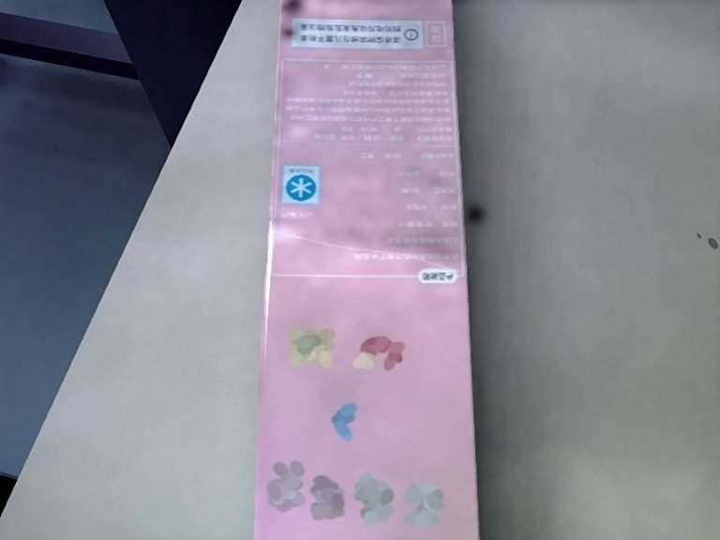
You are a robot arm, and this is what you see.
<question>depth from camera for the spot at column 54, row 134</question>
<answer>1.183 m</answer>
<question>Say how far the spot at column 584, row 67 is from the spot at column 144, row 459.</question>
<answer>0.207 m</answer>
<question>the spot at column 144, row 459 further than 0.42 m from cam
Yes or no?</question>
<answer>No</answer>
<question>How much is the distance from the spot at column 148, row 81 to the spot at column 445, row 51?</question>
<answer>0.558 m</answer>
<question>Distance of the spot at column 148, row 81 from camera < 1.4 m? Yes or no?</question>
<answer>Yes</answer>
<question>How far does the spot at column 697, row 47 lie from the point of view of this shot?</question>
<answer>0.292 m</answer>
